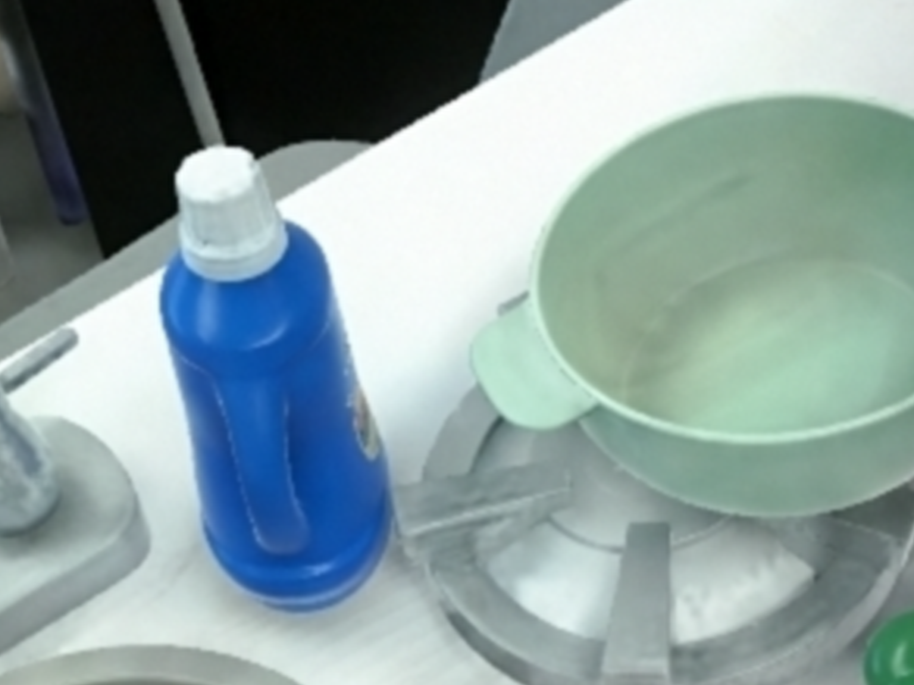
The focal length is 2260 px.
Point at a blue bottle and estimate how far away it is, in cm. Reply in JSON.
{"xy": [251, 392], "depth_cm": 53.6}
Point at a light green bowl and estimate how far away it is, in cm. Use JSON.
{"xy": [834, 370], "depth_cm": 57.7}
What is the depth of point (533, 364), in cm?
54.1
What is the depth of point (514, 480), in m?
0.588
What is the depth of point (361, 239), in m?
0.690
